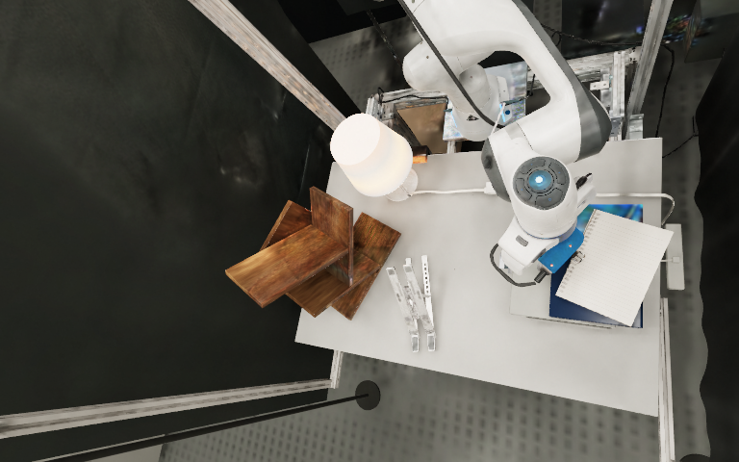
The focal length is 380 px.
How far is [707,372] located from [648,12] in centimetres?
161.0

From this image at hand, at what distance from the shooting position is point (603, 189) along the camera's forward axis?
906mm

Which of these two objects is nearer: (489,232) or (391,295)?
(489,232)

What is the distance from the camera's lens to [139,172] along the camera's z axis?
888mm

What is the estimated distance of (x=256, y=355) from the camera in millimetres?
1225

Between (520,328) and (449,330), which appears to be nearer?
(520,328)

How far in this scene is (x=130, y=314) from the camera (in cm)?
87.4

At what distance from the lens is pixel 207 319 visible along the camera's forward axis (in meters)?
1.057

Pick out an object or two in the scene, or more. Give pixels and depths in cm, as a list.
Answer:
- white glowing lamp (362,154): 90.2 cm
- brown wooden shelf (315,241): 95.1 cm
- blue book (570,310): 74.2 cm

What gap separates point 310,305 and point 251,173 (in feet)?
1.603

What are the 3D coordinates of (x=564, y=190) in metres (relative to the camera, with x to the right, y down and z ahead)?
(0.250, -0.053, 0.488)

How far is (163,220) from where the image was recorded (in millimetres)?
940

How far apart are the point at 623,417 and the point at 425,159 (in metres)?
1.260

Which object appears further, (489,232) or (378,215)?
(378,215)

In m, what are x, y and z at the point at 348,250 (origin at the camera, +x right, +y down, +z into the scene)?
(-0.051, 0.049, 0.943)

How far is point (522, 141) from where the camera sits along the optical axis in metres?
0.549

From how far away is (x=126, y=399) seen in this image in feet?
2.849

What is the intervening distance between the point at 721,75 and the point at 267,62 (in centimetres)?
149.0
